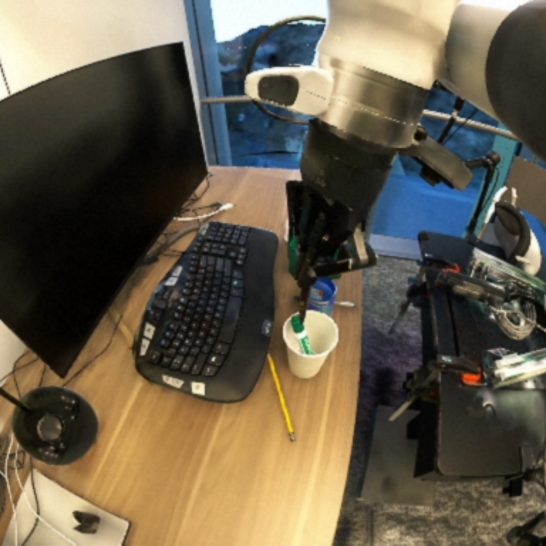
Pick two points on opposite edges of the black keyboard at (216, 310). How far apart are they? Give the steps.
Actual size ≈ 25.5 cm
Opposite edges: (152, 294), (272, 324)
Size in pixels = √((272 − 152)² + (324 − 294)²) = 124 px
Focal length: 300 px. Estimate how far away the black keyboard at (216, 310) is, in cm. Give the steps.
Depth = focal length × actual size ÷ size in pixels = 300 × 25.5 ÷ 124 = 61.7 cm
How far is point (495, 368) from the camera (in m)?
0.360
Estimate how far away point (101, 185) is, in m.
0.491
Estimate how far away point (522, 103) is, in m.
0.080
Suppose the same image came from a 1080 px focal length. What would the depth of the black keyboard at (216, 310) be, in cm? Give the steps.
Depth = focal length × actual size ÷ size in pixels = 1080 × 25.5 ÷ 124 = 222.1 cm
